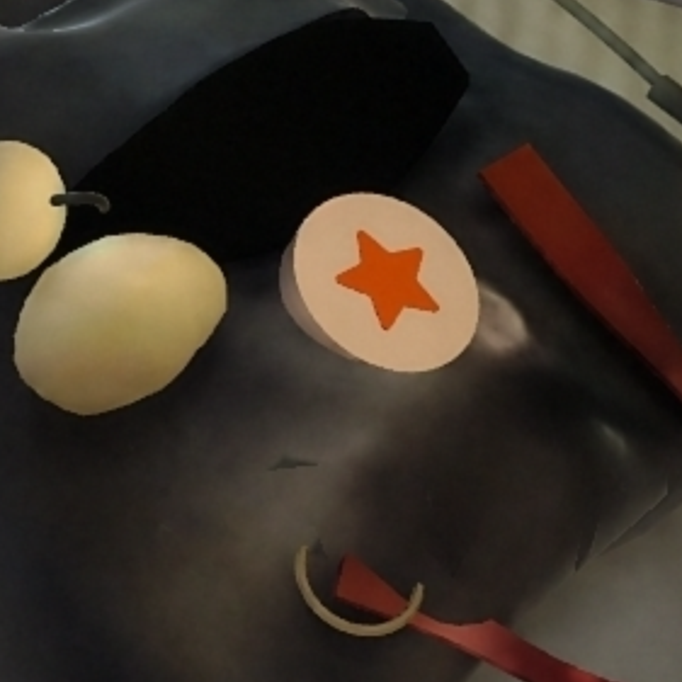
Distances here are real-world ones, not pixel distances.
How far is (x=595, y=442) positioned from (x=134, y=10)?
7.35 inches

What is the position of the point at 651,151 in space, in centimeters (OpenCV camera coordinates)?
(10.4, -6.4, 51.7)

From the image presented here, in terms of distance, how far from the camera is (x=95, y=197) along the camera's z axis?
0.368 meters

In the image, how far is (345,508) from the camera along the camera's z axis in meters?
0.407

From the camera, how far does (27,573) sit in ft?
1.273

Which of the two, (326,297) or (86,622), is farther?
(326,297)

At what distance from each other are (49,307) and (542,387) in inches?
5.93

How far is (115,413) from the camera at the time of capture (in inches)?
15.91

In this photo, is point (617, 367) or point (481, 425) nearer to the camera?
point (481, 425)

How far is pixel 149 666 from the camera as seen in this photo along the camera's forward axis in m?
0.384

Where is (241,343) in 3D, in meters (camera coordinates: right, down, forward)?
(-0.028, 0.001, 0.411)

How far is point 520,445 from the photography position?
0.418m

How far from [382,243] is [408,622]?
0.107m

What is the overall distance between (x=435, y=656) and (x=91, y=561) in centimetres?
9.9

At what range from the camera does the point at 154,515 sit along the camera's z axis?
39.8 centimetres

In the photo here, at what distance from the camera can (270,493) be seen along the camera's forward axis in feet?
1.328

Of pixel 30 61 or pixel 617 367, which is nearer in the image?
pixel 30 61
